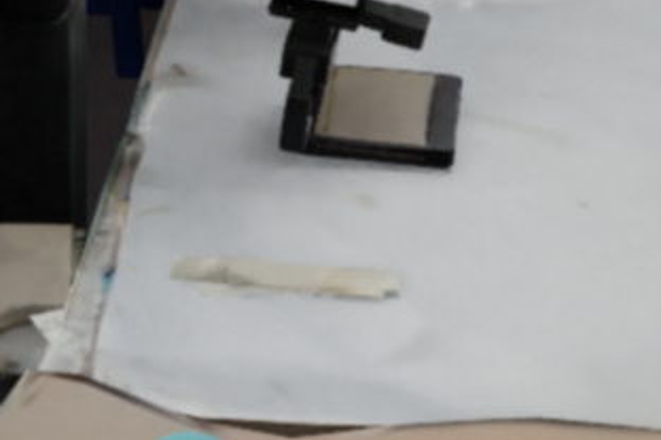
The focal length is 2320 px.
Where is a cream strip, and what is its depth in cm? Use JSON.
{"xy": [327, 280], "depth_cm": 232.9}
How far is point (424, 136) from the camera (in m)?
2.596
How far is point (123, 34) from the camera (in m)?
4.416
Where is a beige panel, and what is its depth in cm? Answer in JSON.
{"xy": [371, 100], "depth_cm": 266.4}
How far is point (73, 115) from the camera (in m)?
2.785
